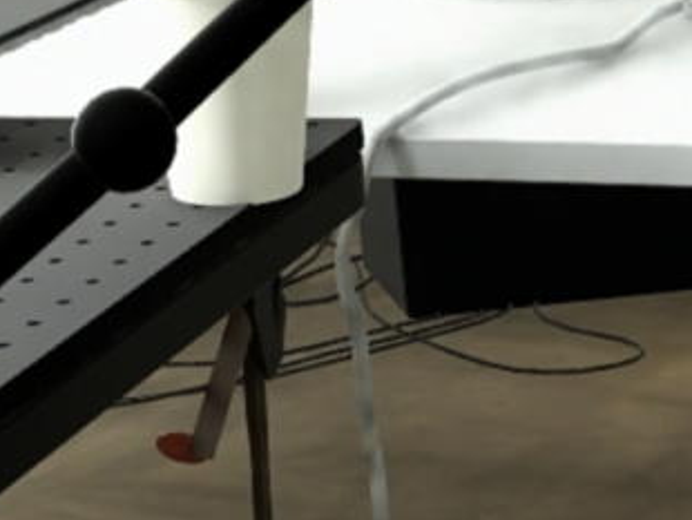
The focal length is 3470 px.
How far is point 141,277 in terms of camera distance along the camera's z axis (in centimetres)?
146.4

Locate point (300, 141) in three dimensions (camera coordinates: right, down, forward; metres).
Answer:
(-0.021, -0.054, 1.573)

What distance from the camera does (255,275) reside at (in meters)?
1.561

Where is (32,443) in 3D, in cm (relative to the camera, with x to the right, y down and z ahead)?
(-12.3, 7.2, 135.8)

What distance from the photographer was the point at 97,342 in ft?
4.652

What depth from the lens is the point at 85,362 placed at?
1403 millimetres

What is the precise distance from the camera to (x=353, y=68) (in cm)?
197.3

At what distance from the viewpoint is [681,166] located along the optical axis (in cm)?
175.4

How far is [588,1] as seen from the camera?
211.1cm

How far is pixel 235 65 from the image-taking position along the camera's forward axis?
4.310ft

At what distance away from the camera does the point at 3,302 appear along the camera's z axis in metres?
1.447
